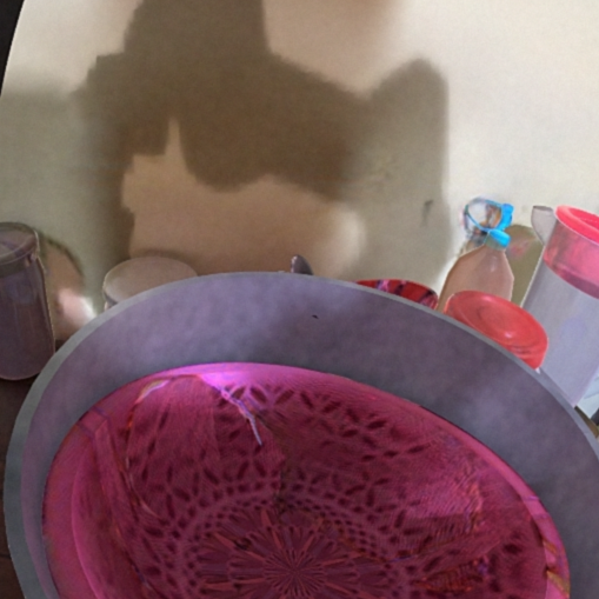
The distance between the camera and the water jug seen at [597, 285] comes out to 0.276 m.
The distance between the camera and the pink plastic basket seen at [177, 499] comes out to 0.237 m.
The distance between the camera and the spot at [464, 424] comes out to 0.278 m.
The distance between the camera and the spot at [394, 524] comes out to 0.258 m.
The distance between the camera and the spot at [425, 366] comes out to 0.299 m.
